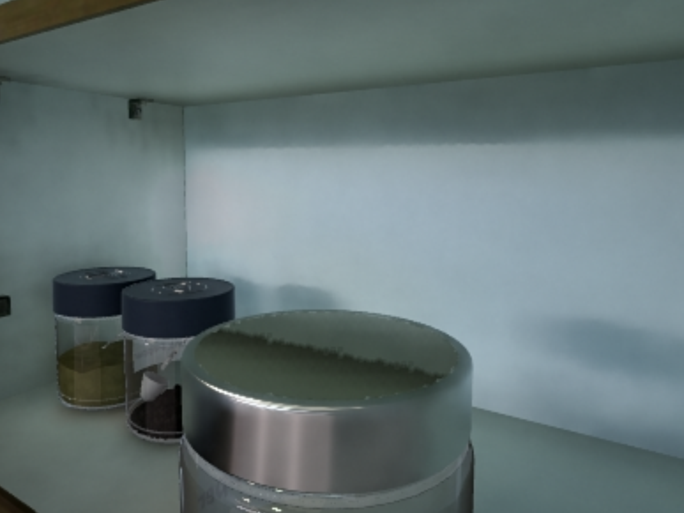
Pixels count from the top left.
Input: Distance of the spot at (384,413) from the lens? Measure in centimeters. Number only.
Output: 10.7
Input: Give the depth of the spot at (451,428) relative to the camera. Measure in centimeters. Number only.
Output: 11.9
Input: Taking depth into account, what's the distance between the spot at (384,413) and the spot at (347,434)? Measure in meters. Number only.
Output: 0.009
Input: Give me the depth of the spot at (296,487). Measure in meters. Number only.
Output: 0.107
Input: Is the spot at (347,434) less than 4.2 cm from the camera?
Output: No.
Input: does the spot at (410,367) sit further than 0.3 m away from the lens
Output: No.
